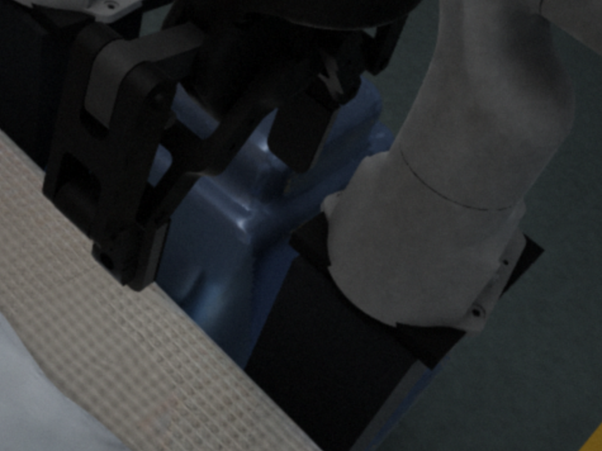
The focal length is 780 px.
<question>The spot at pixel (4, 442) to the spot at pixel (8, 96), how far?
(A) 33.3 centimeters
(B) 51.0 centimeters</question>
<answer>B</answer>
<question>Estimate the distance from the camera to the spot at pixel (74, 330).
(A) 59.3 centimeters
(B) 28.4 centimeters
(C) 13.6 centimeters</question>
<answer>A</answer>
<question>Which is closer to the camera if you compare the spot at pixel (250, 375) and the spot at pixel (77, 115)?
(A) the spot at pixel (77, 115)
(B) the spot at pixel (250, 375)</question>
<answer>A</answer>
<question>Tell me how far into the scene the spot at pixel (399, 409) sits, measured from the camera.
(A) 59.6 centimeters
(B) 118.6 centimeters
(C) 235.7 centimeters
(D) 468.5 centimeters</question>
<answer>B</answer>
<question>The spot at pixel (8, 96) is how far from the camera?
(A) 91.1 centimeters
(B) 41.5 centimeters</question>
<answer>A</answer>
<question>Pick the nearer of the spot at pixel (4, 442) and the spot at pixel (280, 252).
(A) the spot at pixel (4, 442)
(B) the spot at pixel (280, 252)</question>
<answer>A</answer>
